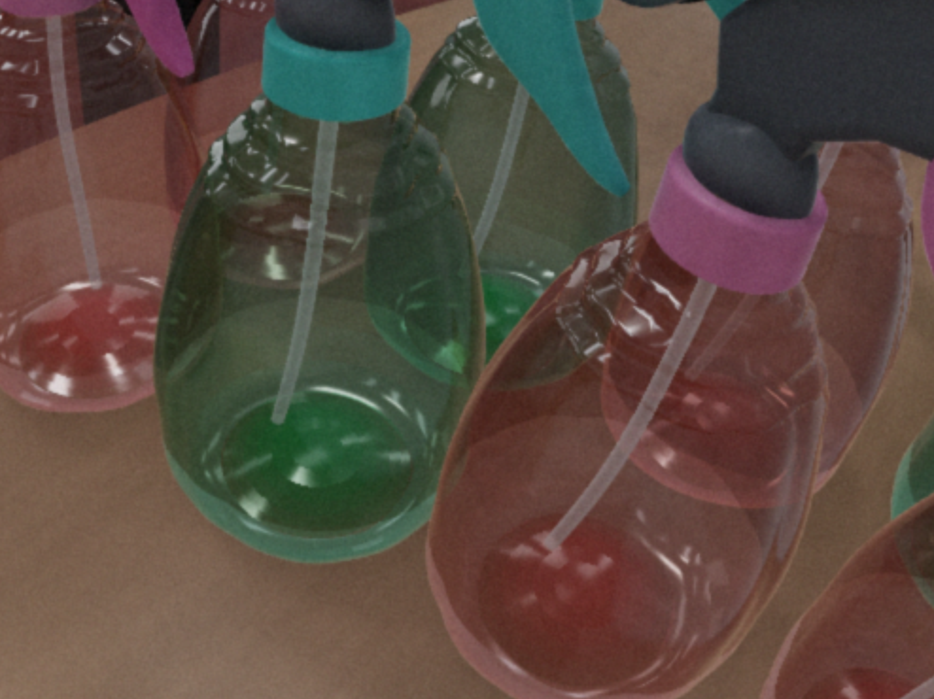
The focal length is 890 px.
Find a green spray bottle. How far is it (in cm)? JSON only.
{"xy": [275, 267], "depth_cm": 17.6}
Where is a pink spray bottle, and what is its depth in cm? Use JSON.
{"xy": [613, 550], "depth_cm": 16.0}
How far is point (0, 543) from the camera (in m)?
0.219
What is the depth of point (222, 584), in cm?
22.3
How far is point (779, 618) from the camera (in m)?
0.237
